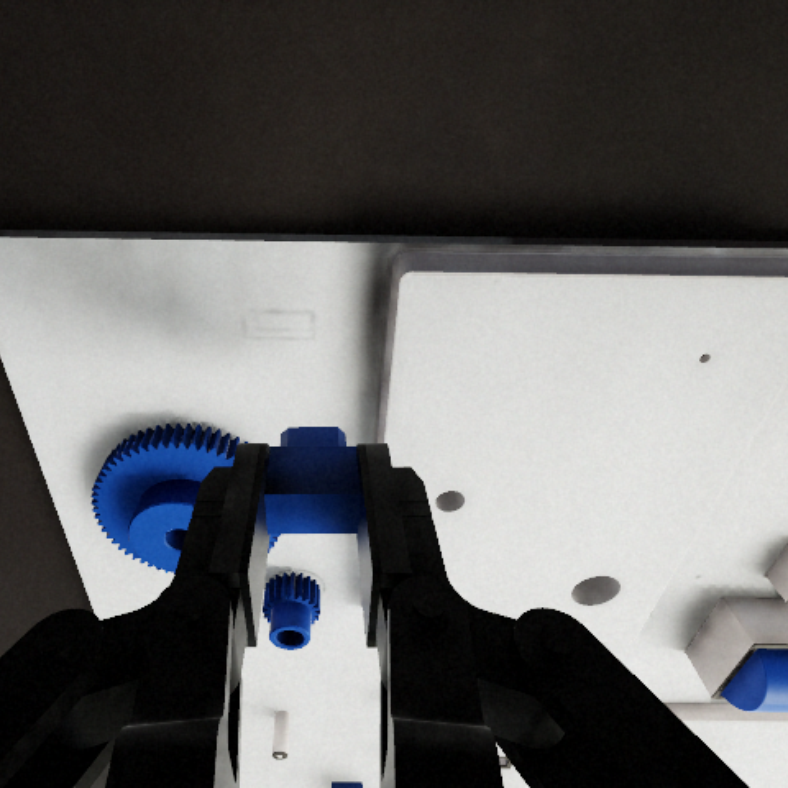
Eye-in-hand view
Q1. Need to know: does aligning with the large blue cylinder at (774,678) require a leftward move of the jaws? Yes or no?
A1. no

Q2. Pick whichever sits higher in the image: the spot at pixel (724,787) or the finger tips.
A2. In the image, the finger tips appear higher than the spot at pixel (724,787).

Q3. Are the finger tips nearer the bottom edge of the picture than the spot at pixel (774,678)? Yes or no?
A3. No.

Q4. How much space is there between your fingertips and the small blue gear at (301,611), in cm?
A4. Around 10 centimetres to the small blue gear at (301,611).

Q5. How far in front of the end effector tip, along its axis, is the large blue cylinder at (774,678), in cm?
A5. The large blue cylinder at (774,678) is 2 centimetres ahead.

